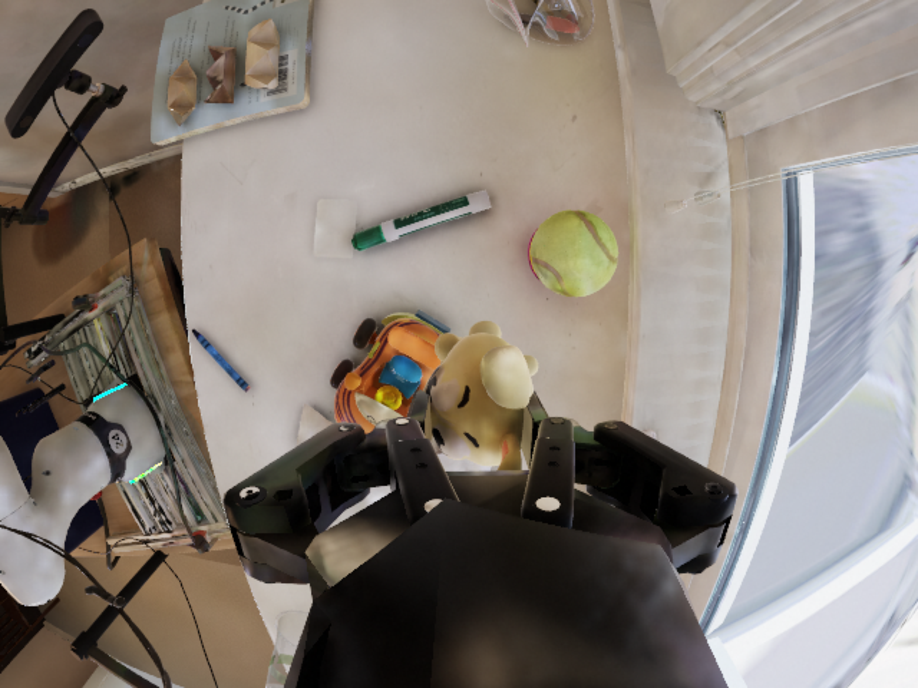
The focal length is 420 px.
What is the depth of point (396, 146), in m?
0.332
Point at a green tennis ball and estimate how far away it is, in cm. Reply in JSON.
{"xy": [588, 258], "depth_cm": 25.8}
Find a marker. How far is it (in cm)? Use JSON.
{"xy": [465, 208], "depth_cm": 32.7}
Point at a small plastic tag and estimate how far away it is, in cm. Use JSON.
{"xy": [332, 245], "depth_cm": 34.8}
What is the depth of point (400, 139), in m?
0.331
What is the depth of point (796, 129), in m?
0.181
